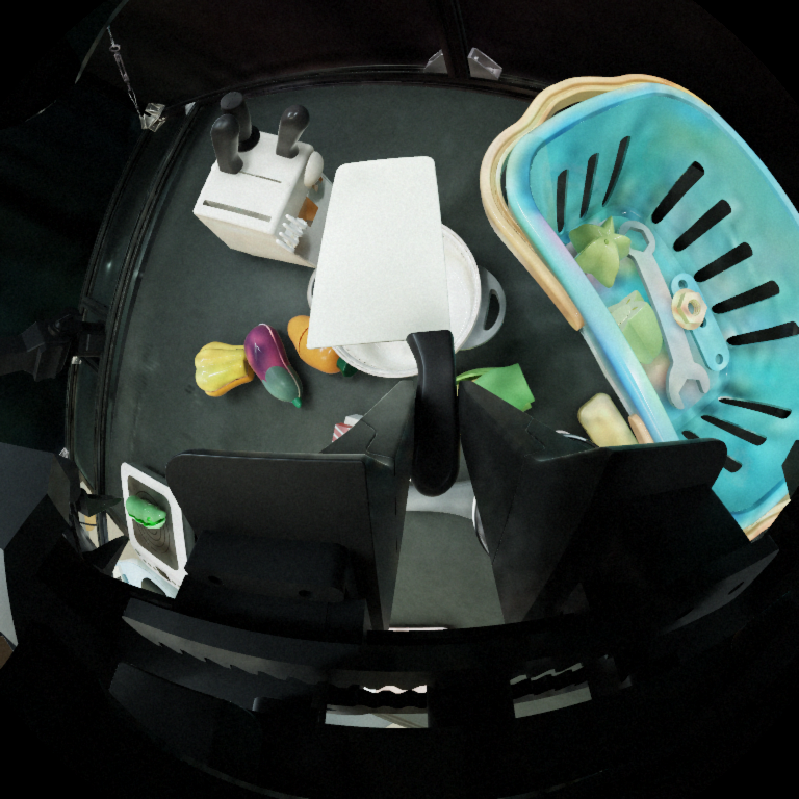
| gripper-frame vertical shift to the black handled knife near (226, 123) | 4.8 inches up. |
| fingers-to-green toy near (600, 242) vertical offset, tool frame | 2.1 inches up. |
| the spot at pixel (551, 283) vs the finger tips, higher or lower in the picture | Higher. |
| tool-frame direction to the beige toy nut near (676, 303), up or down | Up. |
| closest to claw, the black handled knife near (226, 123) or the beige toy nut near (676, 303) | The black handled knife. |
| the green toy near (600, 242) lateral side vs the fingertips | Right. |
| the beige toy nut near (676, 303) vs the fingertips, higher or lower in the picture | Higher. |
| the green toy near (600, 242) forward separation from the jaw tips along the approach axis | 5.3 inches. |
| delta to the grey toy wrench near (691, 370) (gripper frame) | 8.9 inches to the right / 1.1 inches down / 3.7 inches forward. |
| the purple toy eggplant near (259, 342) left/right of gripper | Left. |
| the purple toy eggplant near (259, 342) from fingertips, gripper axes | 5.3 inches to the left / 1.7 inches down / 6.8 inches forward. |
